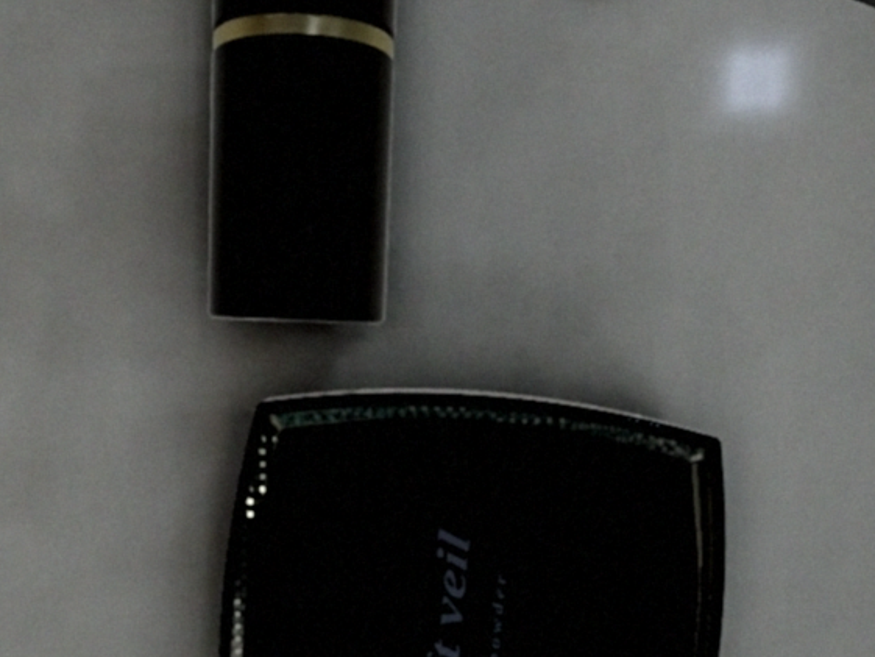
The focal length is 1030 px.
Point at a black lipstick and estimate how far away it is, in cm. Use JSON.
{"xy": [312, 85], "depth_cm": 12.7}
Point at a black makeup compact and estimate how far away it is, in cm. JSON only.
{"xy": [414, 643], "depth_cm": 13.8}
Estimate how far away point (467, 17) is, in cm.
14.9
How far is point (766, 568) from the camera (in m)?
0.157
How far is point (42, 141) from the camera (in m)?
0.155
